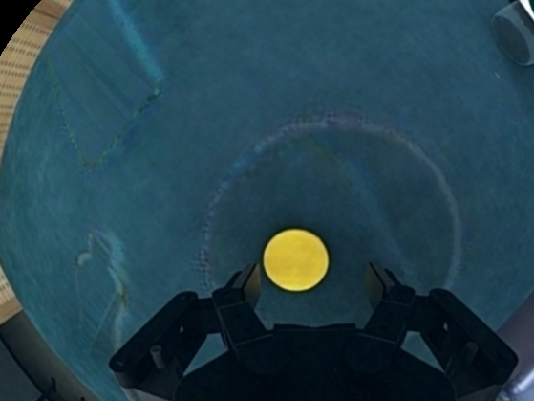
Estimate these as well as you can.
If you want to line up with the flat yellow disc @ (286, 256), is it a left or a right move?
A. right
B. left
B
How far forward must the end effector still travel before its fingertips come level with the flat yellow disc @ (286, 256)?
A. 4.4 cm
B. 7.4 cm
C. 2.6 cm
C
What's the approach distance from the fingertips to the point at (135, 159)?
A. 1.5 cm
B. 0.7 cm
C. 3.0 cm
C
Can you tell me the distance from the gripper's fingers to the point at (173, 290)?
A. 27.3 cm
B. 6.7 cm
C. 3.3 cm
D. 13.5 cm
D
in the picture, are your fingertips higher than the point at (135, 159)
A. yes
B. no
B
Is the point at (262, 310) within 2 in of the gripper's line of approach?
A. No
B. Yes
A
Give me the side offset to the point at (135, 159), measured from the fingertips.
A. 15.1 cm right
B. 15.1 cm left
B
